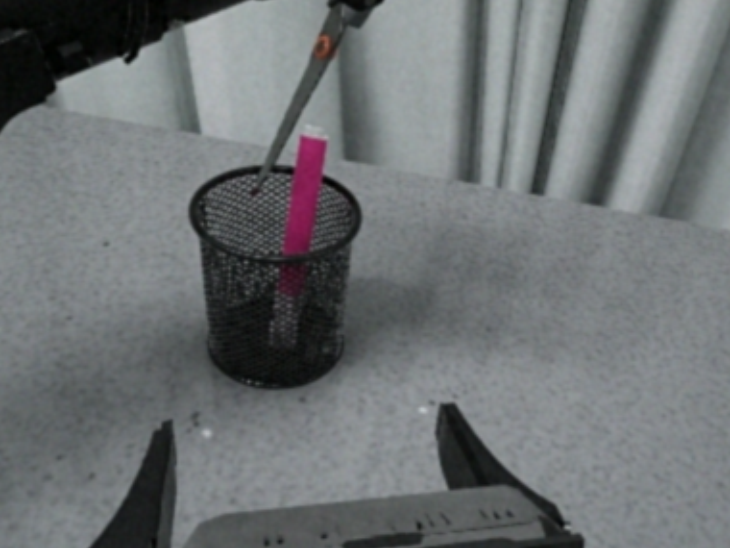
**So how far away from us is the pink pen near (x=310, y=139) in this picture (centimetres)?**
about 44.3 cm

**How much distance lies between the black mesh bin near (x=317, y=358) and the spot at pixel (x=508, y=327), point to point (centimetres)?**
about 14.0 cm

**What is the depth value of the spot at pixel (x=223, y=447) (centimetres)?**
about 42.7 cm

